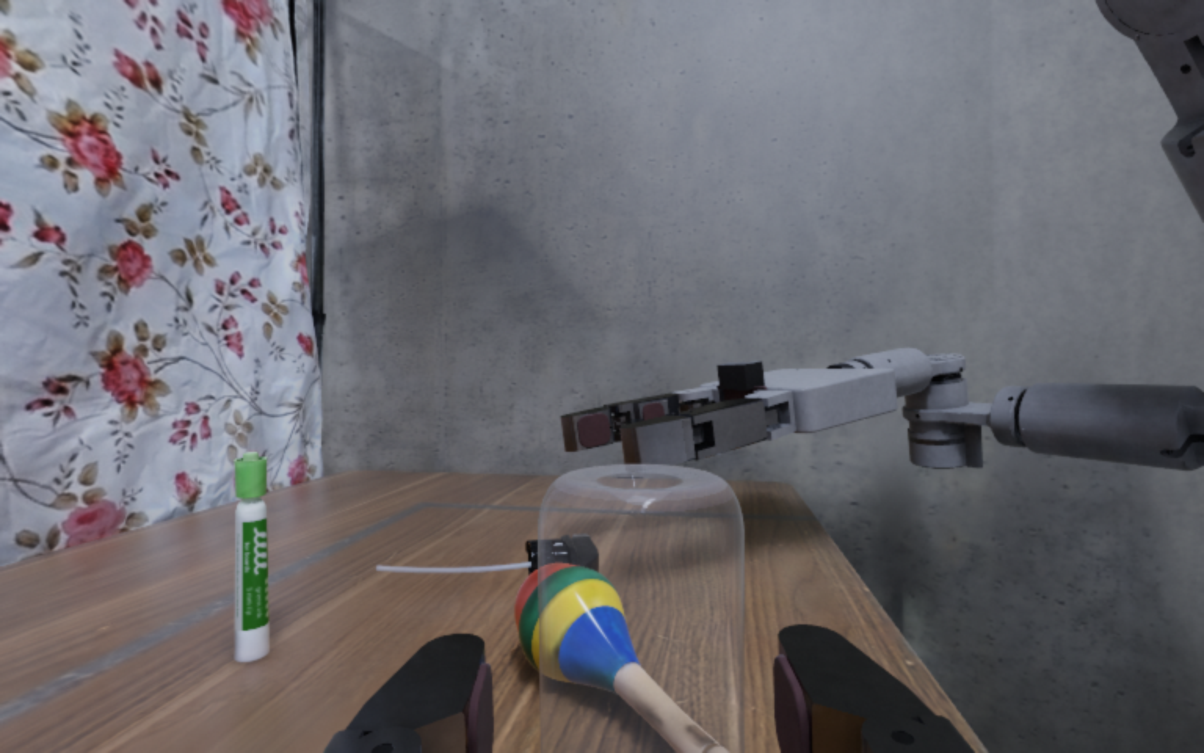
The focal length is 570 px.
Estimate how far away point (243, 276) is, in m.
0.805
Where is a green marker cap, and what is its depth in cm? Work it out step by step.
Pixel: (246, 476)
Endpoints: (250, 451), (250, 497)
Span in the image = 497 − 451 = 46 px
Physical span ≈ 2.7 cm
Depth = focal length × physical span / span in the image = 570 × 2.7 / 46 = 33.5 cm
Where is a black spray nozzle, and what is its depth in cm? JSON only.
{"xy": [533, 567], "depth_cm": 44.8}
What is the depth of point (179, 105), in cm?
72.1
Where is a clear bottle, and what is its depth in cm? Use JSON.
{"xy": [640, 604], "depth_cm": 14.1}
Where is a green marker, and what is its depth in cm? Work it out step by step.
Pixel: (253, 546)
Endpoints: (251, 497), (251, 661)
Span in the image = 661 − 497 = 164 px
Physical span ≈ 9.6 cm
Depth = focal length × physical span / span in the image = 570 × 9.6 / 164 = 33.4 cm
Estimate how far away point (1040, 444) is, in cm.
56.7
